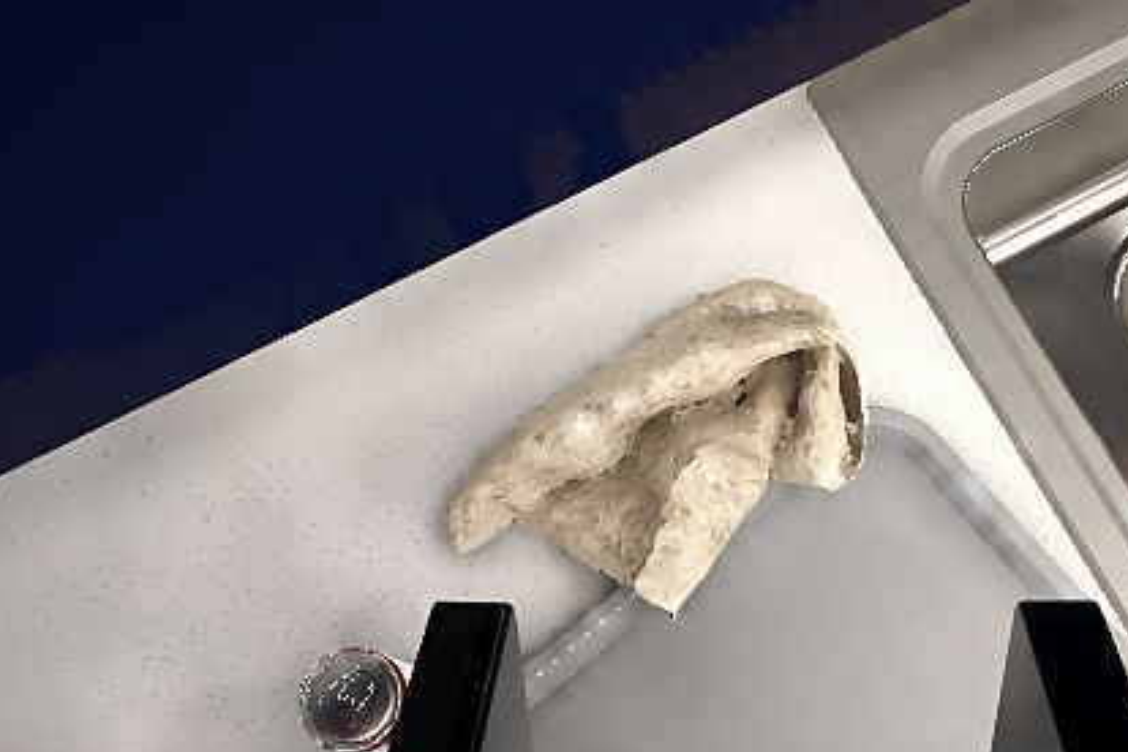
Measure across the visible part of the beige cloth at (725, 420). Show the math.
True span: about 21.2 cm
Edge pixels: (564, 548), (841, 329)
Apparent span = sqrt((841 - 564)^2 + (548 - 329)^2) = 353 px
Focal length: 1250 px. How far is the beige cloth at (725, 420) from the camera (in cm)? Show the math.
Depth = focal length * true span / apparent span = 1250 * 21.2 / 353 = 75.1 cm
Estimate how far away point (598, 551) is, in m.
0.754
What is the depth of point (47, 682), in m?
0.763
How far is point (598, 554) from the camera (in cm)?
75.3
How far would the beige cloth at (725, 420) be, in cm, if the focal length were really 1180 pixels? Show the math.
Depth = focal length * true span / apparent span = 1180 * 21.2 / 353 = 70.9 cm
